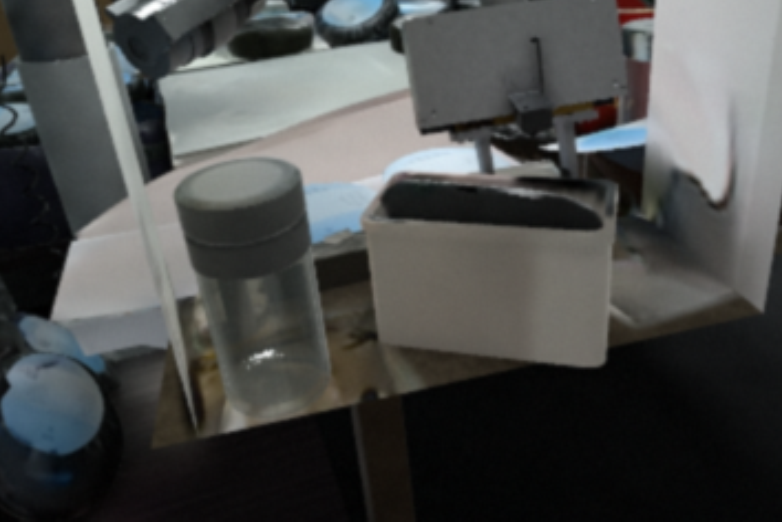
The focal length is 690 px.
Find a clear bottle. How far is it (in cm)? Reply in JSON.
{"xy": [261, 343], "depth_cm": 42.2}
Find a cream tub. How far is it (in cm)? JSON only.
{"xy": [423, 270], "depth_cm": 47.2}
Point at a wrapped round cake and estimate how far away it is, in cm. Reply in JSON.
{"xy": [36, 434], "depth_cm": 90.4}
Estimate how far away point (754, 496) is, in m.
1.30
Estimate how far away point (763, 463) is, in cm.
137.0
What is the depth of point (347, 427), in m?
1.53
